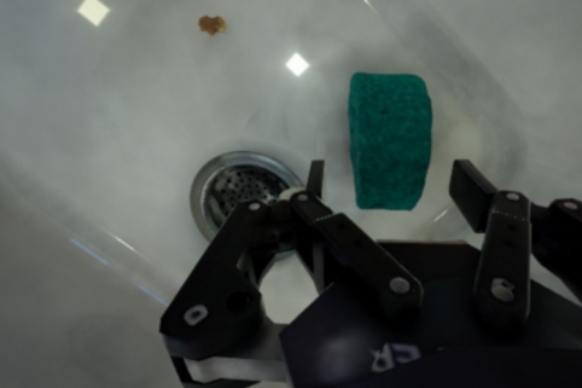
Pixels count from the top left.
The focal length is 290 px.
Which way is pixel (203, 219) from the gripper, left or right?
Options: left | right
left
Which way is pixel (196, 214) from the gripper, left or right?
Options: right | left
left
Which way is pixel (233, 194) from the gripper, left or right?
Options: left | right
left
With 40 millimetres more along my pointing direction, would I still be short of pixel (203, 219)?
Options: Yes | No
Yes
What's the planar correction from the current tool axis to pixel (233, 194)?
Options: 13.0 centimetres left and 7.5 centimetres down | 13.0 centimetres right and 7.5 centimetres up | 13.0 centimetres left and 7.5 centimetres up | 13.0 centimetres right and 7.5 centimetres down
13.0 centimetres left and 7.5 centimetres down
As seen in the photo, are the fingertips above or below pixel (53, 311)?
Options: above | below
above
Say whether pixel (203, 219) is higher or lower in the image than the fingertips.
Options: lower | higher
lower
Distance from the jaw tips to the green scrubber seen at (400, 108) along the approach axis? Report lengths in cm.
0.7 centimetres
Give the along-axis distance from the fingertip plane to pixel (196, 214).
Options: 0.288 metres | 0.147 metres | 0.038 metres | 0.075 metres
0.075 metres
